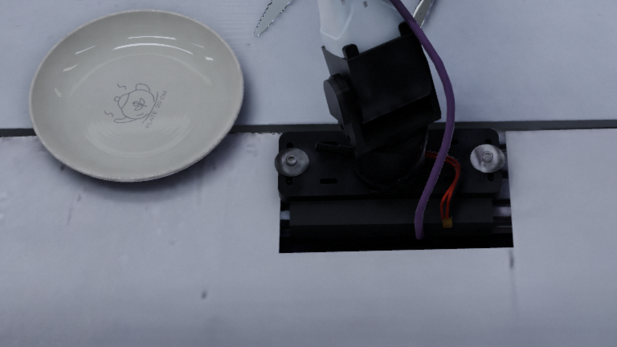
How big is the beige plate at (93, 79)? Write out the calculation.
Physical size ≈ 19.9 cm
Opposite edges: (28, 95), (243, 95)
Size in the image = 243 − 28 = 215 px
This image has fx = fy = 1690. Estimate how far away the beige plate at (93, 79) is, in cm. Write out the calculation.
Distance from the camera = focal length × physical size / size in the image = 1690 × 19.9 / 215 = 156.4 cm
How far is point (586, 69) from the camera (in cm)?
160.4
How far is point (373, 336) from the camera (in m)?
1.433
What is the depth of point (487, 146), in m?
1.523
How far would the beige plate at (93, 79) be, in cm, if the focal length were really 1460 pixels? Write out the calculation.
Distance from the camera = focal length × physical size / size in the image = 1460 × 19.9 / 215 = 135.1 cm
